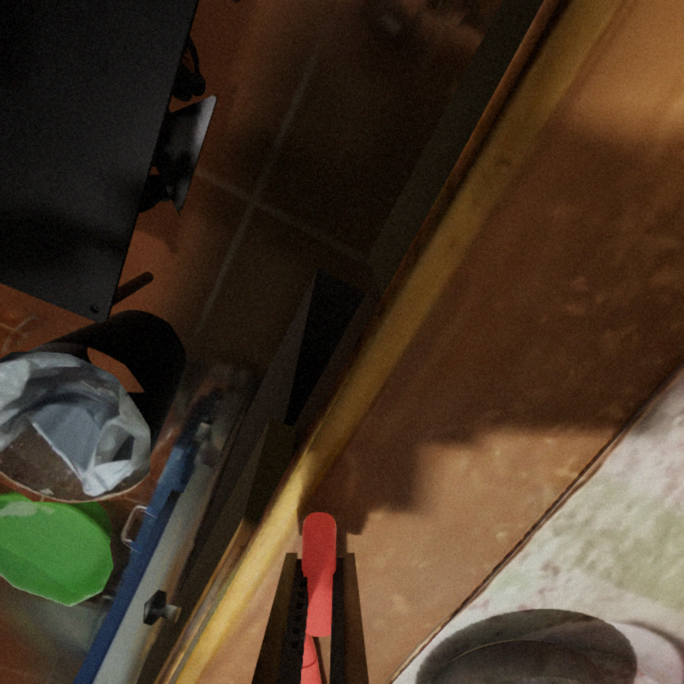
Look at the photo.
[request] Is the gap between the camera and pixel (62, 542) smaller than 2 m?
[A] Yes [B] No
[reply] A
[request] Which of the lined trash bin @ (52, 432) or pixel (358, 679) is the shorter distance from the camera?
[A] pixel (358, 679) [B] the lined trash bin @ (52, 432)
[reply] A
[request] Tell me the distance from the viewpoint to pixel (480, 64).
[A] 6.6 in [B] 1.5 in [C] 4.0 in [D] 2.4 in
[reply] A
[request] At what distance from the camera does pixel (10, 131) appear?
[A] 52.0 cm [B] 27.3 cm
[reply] A
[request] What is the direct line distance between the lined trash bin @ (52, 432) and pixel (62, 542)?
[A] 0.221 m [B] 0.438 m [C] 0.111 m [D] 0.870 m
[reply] B
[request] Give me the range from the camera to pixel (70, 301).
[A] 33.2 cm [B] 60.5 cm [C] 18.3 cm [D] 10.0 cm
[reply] B
